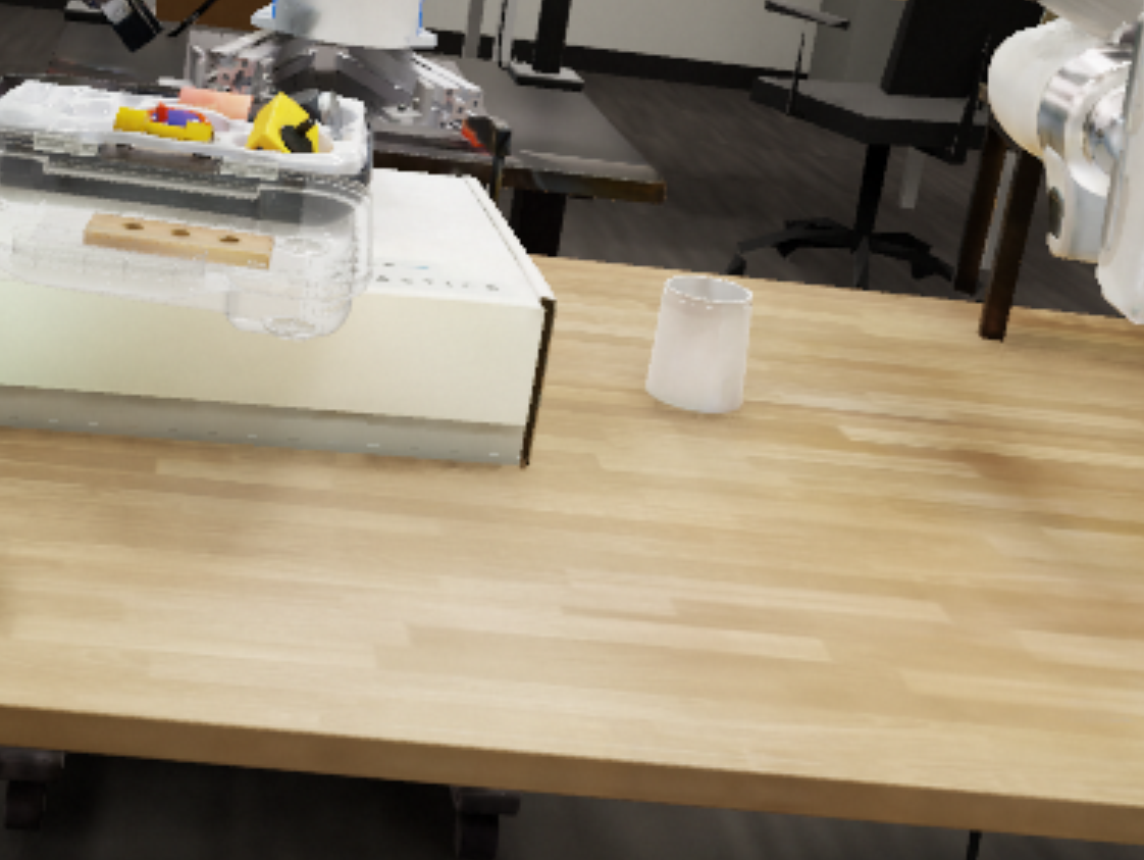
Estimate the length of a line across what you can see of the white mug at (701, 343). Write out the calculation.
Real size ≈ 6.6 cm
Edges: (655, 335), (746, 352)
Size in the image = √((746 − 655)² + (352 − 335)²) = 93 px
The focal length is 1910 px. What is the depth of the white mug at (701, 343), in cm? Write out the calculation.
Depth = focal length × real size / size in the image = 1910 × 6.6 / 93 = 135.5 cm
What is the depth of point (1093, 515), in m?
1.276
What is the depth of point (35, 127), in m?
1.286
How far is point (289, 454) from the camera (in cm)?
120.1
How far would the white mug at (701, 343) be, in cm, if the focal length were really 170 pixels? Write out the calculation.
Depth = focal length × real size / size in the image = 170 × 6.6 / 93 = 12.1 cm
